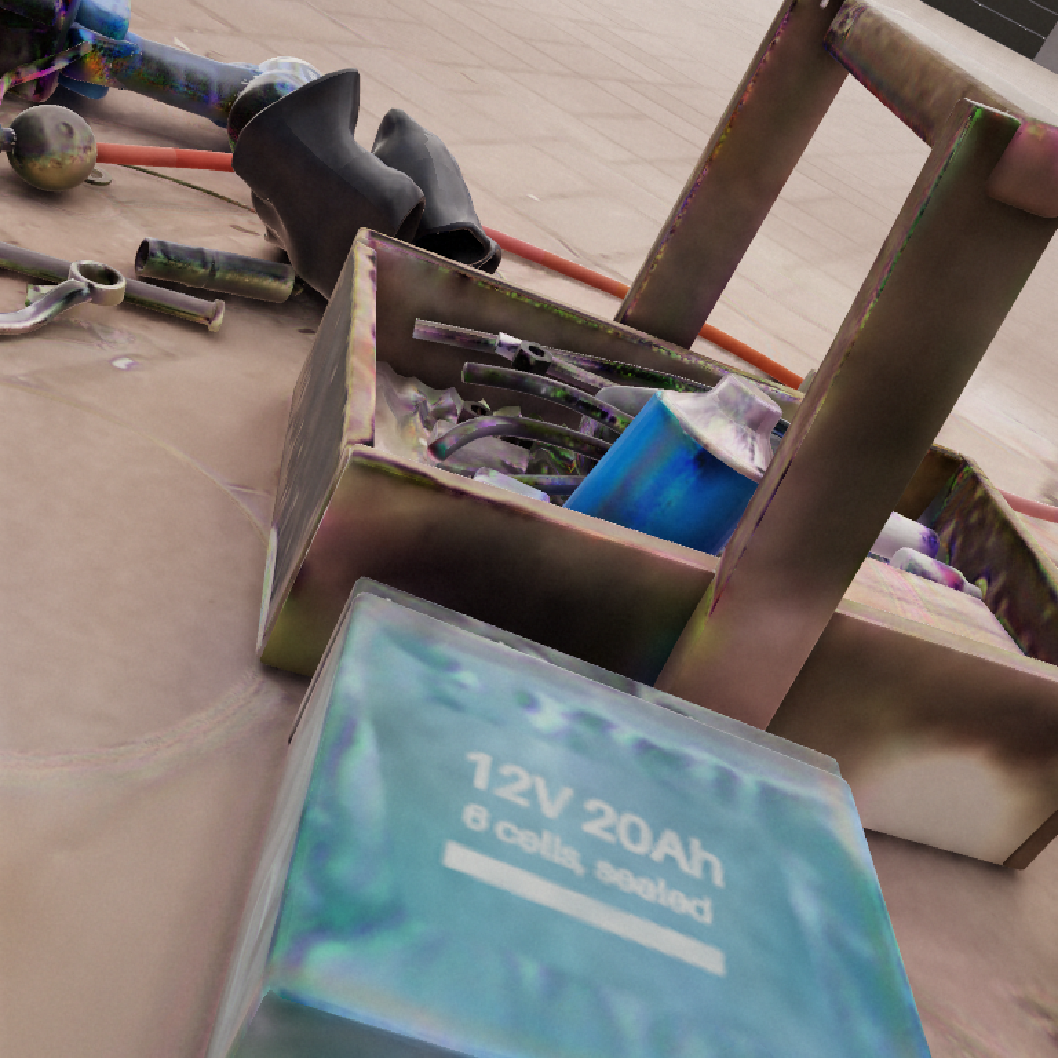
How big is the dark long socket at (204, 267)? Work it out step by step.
Physical size ~ 8.4 cm
Endpoints: (136, 255), (293, 284)
Size in pixels = sqrt((293 - 136)**2 + (284 - 255)**2) = 160 px
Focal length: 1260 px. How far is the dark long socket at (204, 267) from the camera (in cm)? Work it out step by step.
Depth = focal length * physical size / size in pixels = 1260 * 8.4 / 160 = 66.2 cm
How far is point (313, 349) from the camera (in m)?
0.612
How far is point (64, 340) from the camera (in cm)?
59.2
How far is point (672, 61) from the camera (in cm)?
210.9
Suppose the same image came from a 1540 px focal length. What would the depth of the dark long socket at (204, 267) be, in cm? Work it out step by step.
Depth = focal length * physical size / size in pixels = 1540 * 8.4 / 160 = 80.8 cm
